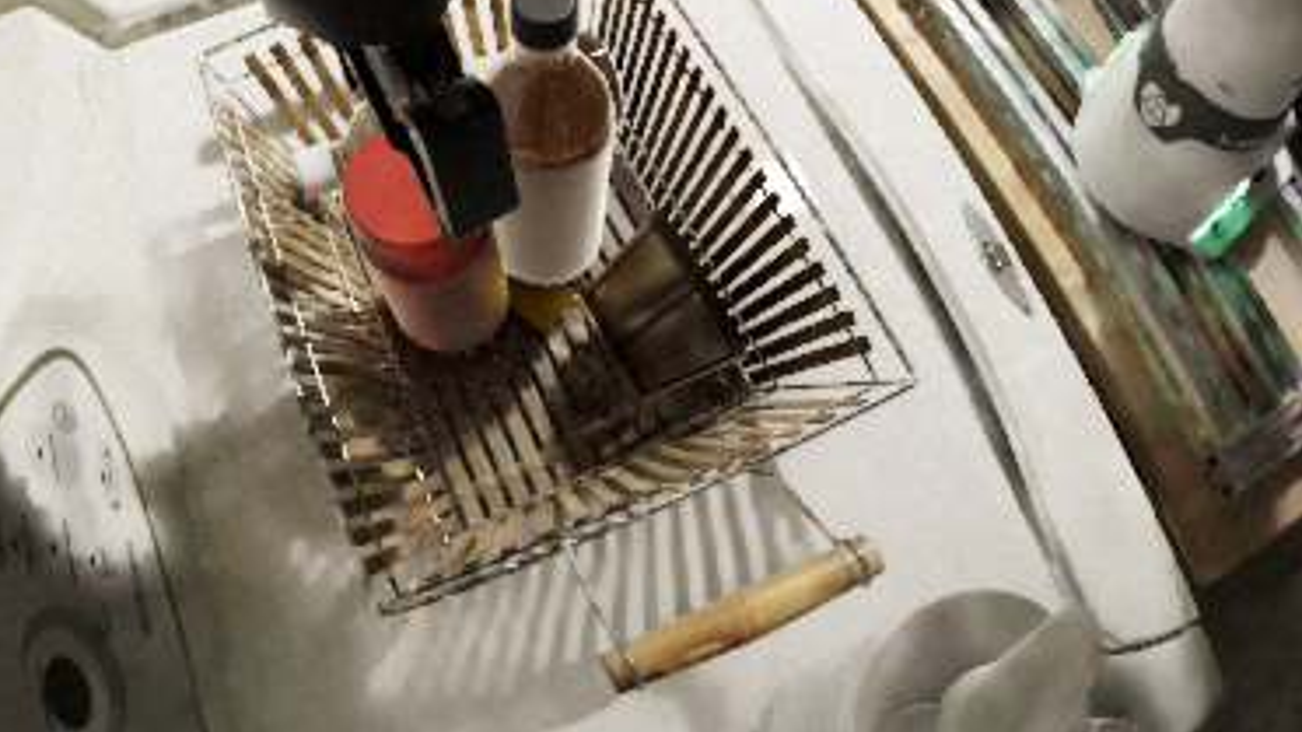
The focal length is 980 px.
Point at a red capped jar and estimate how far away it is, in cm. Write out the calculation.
Pixel: (421, 309)
Edge pixels: (388, 302), (506, 282)
Size in pixels = sqrt((506 - 388)^2 + (302 - 282)^2) = 120 px
Physical size: about 6.2 cm
Depth = focal length * physical size / size in pixels = 980 * 6.2 / 120 = 50.6 cm
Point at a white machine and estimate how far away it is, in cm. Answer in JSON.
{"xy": [792, 5], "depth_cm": 67.8}
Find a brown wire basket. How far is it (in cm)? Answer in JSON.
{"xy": [820, 576], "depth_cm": 33.9}
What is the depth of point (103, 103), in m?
0.614
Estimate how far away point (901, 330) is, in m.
0.524
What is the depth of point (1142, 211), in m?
0.632
